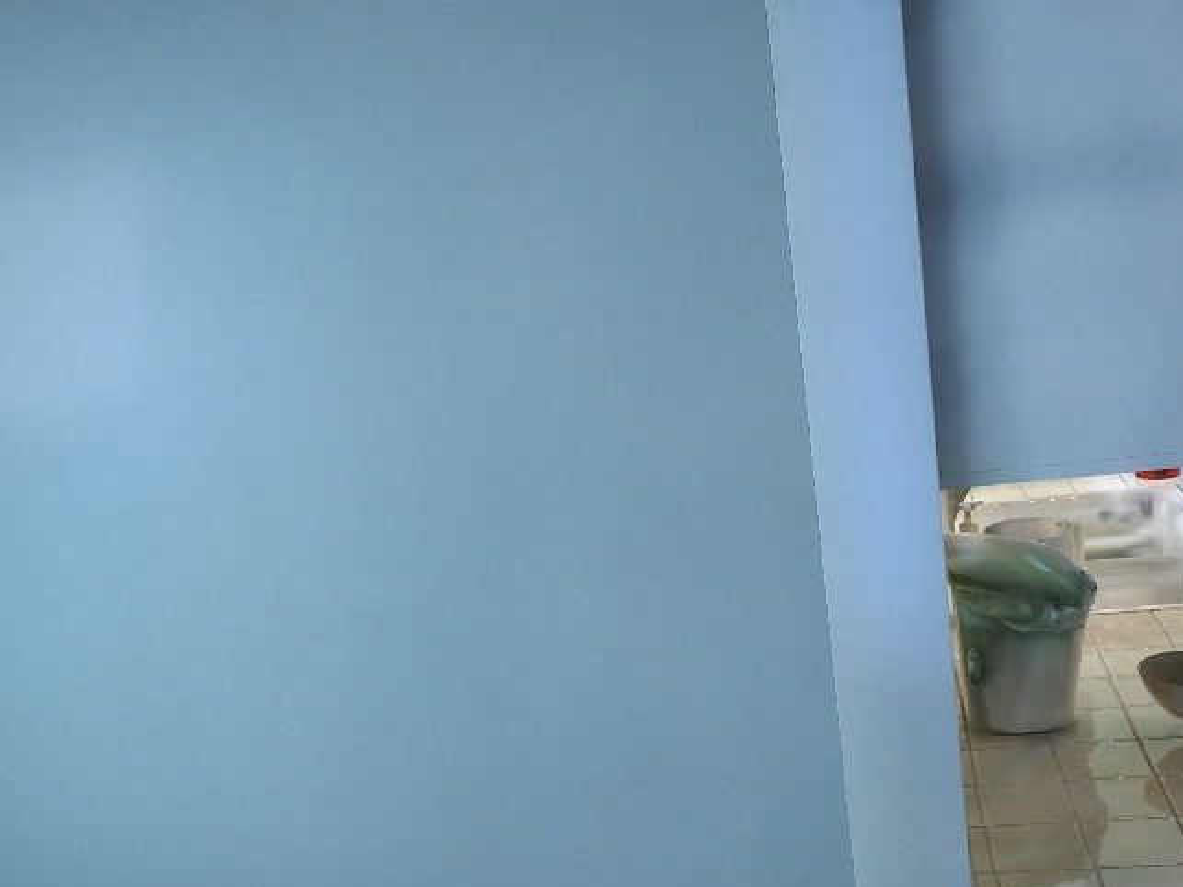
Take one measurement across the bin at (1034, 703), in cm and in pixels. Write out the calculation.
Physical span ≈ 16.0 cm
Edges: (960, 662), (1079, 676)
Apparent span = sqrt((1079 - 960)^2 + (676 - 662)^2) = 120 px
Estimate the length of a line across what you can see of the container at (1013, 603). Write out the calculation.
Physical span ≈ 17.1 cm
Edges: (957, 596), (1089, 613)
Apparent span = sqrt((1089 - 957)^2 + (613 - 596)^2) = 133 px
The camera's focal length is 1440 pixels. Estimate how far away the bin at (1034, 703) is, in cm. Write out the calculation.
Depth = focal length * physical span / apparent span = 1440 * 16.0 / 120 = 192.0 cm
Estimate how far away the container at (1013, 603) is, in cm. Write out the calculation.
Depth = focal length * physical span / apparent span = 1440 * 17.1 / 133 = 185.1 cm
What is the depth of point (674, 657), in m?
1.47
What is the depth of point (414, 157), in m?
1.37
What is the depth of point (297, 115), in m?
1.37
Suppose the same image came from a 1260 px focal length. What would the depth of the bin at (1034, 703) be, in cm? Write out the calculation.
Depth = focal length * physical span / apparent span = 1260 * 16.0 / 120 = 168.0 cm
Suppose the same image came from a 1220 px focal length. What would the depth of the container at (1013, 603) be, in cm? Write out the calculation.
Depth = focal length * physical span / apparent span = 1220 * 17.1 / 133 = 156.9 cm
